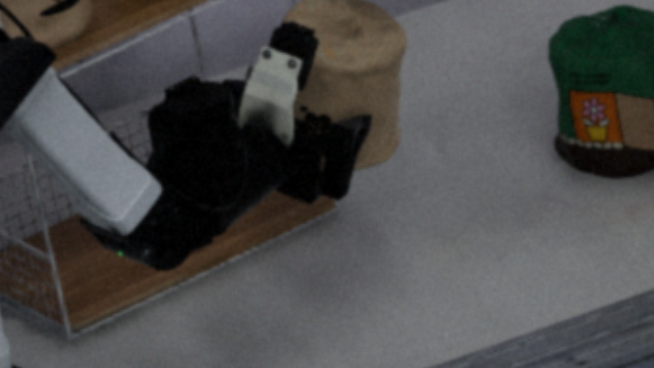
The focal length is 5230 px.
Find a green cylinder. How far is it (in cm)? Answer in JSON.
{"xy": [625, 76], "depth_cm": 470.9}
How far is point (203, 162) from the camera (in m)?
4.33
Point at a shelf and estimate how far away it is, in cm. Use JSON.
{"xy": [117, 20], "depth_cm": 463.4}
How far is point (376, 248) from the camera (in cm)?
471.0
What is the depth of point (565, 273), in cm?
460.3
